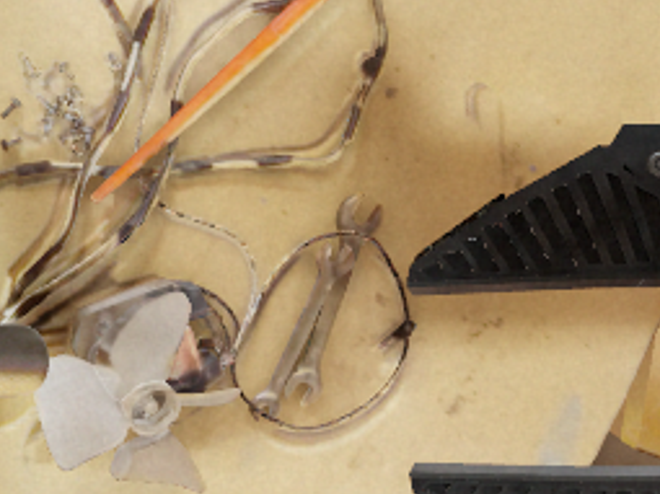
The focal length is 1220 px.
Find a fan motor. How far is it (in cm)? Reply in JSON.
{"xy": [89, 417], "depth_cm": 58.1}
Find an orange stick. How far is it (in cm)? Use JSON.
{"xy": [296, 16], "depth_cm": 61.1}
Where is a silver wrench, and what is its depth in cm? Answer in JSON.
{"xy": [324, 327], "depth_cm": 69.1}
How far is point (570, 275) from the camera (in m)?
0.23
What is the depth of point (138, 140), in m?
0.62
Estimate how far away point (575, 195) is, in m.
0.23
